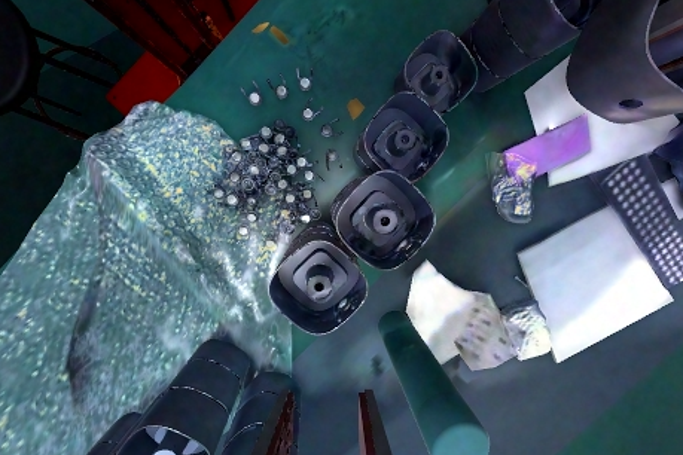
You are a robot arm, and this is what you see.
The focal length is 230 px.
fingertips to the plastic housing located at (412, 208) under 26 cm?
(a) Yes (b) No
a
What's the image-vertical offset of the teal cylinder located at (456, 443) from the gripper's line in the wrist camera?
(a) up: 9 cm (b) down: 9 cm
b
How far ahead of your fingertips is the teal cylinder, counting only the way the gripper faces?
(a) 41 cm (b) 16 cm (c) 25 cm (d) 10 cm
d
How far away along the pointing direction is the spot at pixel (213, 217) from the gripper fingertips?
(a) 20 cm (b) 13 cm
a
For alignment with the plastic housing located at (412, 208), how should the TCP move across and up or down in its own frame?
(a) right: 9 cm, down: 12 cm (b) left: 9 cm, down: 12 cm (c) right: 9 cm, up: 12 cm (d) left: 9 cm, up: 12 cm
c
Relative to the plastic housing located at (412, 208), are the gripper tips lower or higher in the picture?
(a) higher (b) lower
b
